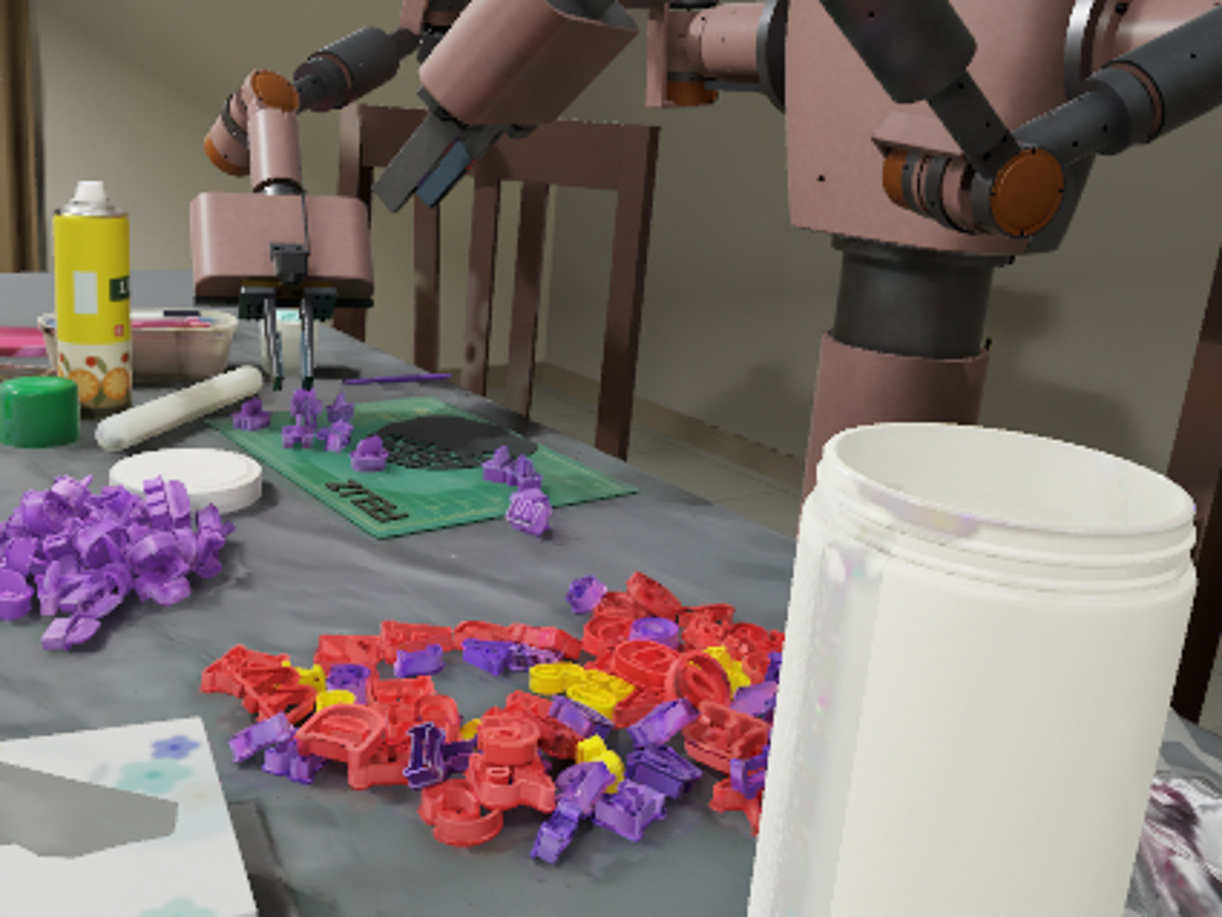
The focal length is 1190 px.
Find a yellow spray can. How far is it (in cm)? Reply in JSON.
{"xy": [84, 251], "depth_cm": 93.8}
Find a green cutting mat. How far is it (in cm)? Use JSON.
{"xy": [403, 490], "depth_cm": 84.9}
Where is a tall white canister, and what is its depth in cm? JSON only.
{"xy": [941, 610], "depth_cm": 28.1}
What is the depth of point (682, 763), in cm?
50.8
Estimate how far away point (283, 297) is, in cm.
96.2
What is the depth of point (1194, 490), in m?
0.734
